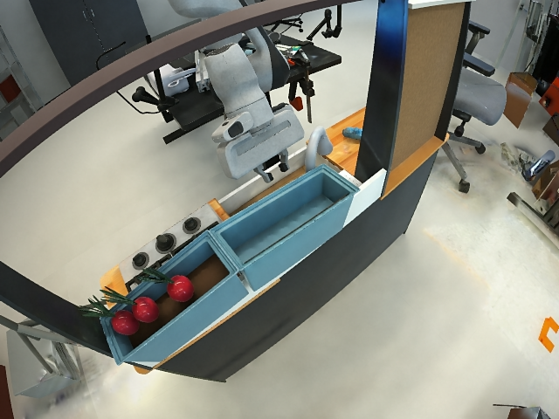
**Question:** Distance of the teal planter box at (304,211) from the lens?
**Answer:** 22 inches

**Question:** Camera-to-tap spout at (314,147) range?
**Answer:** 21 inches

**Question:** Can you tell how far the toy radish at (177,283) is from the camera?
**Answer:** 17 inches

**Question:** How far does the camera sit from point (266,355)?
**Answer:** 40 inches

**Question:** Is the distance from the camera to the chair at (483,94) smaller than the distance from the camera to point (31,325)?
**Answer:** No

**Question:** How far is the chair at (483,94) away from the tap spout at (314,147)?
**Answer:** 45 inches

